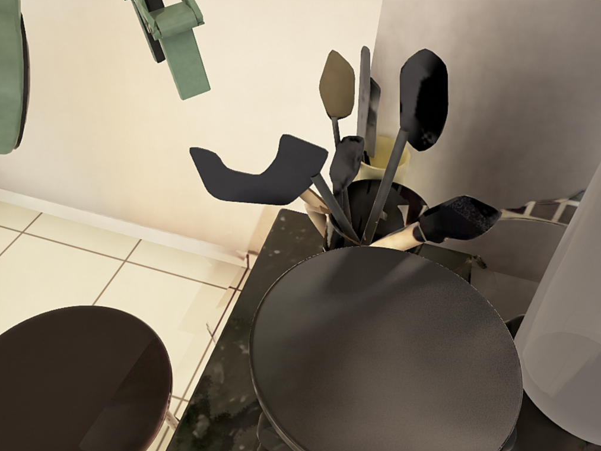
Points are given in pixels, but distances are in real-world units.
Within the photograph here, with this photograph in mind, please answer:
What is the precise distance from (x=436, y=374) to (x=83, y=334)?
881 mm

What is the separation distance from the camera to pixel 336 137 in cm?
50.5

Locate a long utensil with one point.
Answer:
(363,117)

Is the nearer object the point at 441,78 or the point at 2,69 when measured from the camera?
the point at 2,69

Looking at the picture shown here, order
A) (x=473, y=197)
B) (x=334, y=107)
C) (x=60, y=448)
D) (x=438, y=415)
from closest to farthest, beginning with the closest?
(x=438, y=415)
(x=473, y=197)
(x=334, y=107)
(x=60, y=448)

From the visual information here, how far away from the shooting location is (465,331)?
34.1 centimetres

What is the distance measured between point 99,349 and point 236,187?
0.72 meters

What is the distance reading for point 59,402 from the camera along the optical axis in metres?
0.93

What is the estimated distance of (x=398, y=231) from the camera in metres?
0.48

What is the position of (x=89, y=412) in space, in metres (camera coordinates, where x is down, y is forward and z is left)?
(0.327, 0.915, 0.369)

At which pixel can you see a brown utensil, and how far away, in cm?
(343, 98), 48.2 cm

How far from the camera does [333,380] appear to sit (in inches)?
12.20

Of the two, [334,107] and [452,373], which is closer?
[452,373]

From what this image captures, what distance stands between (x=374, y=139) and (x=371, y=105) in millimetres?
40

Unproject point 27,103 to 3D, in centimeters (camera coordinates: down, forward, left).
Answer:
(-5.0, 21.4, 11.1)

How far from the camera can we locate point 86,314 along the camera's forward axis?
41.79 inches

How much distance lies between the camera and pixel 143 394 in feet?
3.11

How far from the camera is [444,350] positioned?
0.33m

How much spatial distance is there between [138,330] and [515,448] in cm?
76.1
